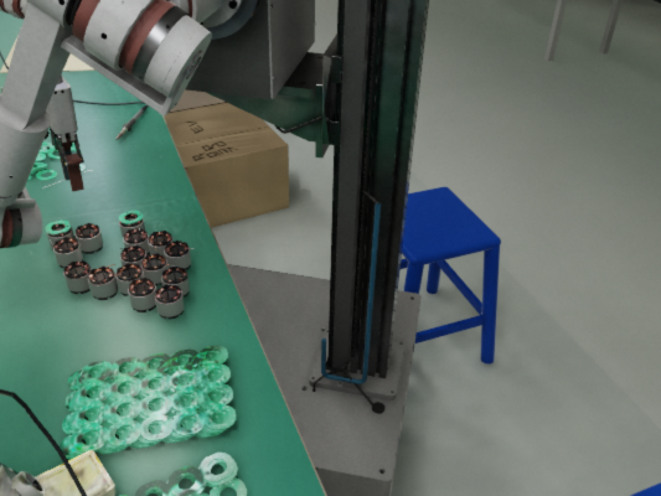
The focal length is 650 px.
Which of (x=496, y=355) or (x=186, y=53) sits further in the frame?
(x=496, y=355)

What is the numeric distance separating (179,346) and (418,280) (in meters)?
0.852

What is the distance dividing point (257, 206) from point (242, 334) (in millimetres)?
1610

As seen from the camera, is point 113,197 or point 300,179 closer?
point 113,197

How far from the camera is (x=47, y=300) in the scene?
3.607ft

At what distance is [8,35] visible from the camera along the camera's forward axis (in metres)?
2.125

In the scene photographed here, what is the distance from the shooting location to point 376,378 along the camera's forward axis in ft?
4.597

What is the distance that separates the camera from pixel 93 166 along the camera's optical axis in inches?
57.55

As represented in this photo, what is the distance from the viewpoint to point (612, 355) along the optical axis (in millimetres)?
2059

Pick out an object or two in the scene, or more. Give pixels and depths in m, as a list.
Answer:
- green ring panel (103, 432): 0.867 m
- ring board panel (171, 486): 0.808 m
- stator (101, 288): 1.085 m

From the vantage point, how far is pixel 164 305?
1.049 meters

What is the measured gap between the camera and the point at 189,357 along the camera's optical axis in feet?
3.226

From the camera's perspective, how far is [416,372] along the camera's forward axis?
1.980m

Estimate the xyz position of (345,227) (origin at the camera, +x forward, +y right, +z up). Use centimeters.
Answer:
(115.6, 2.7, 3.6)

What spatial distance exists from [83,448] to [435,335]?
1204mm

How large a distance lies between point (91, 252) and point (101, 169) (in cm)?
31.9

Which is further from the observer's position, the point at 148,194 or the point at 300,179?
the point at 300,179

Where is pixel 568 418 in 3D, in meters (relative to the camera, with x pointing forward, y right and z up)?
(1.851, 0.684, -0.490)
